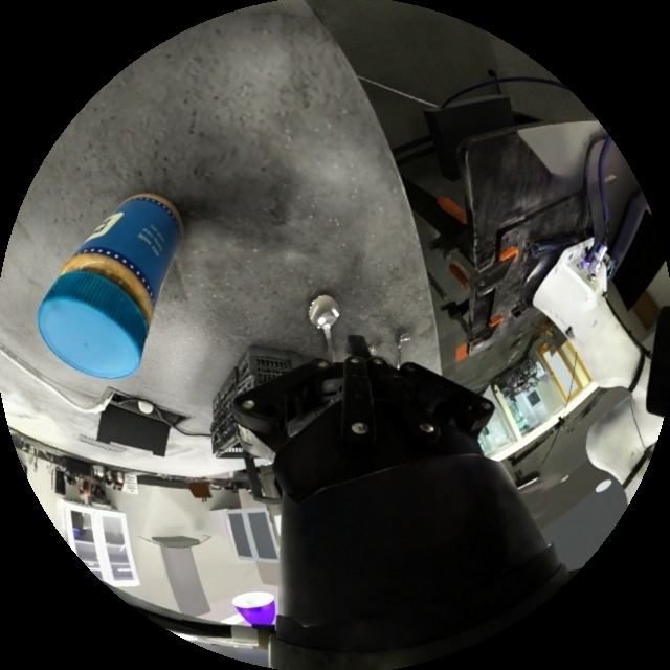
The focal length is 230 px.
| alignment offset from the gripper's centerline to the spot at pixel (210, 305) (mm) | 152 to the left, then 14 up |
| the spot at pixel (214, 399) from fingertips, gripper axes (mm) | 243 to the left, then 200 down, then 177 forward |
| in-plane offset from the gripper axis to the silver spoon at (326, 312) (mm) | 19 to the left, then 16 down |
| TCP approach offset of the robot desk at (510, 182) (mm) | 82 |
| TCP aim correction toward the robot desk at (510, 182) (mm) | 210 to the right, then 178 up |
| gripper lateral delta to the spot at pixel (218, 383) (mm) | 214 to the left |
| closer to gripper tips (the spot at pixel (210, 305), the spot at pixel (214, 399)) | spot at pixel (210, 305) |
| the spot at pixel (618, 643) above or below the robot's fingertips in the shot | below |
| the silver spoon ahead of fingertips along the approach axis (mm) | 133 |
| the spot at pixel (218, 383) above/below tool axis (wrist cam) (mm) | 151 down |
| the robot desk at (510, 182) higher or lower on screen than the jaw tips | higher |
